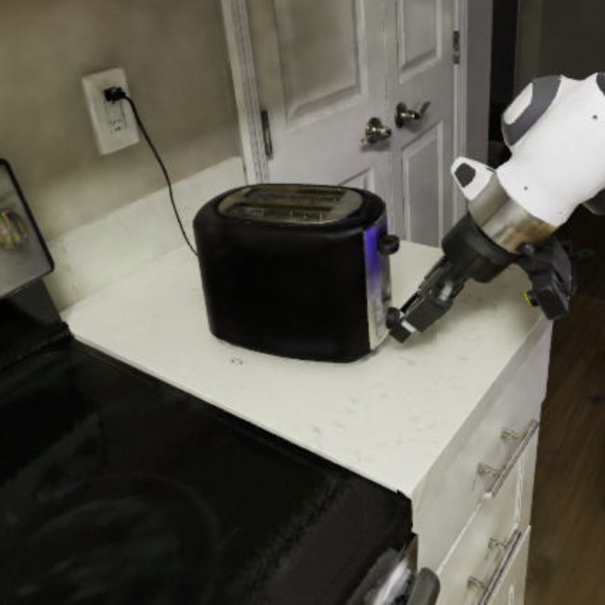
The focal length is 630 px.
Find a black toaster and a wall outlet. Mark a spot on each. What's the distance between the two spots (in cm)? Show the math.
Black toaster: at (281, 279), depth ≈ 74.5 cm
Wall outlet: at (114, 130), depth ≈ 102.3 cm
Offset across the image ≈ 35.9 cm
Depth offset = 102.3 - 74.5 = 27.8 cm
Total distance = √(offset across the image² + depth offset²) = √(35.9² + 27.8²) = 45.4 cm
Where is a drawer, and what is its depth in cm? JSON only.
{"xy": [513, 591], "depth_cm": 114.4}
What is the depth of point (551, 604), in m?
1.418
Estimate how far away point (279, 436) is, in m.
0.694
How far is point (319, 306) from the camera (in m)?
0.743
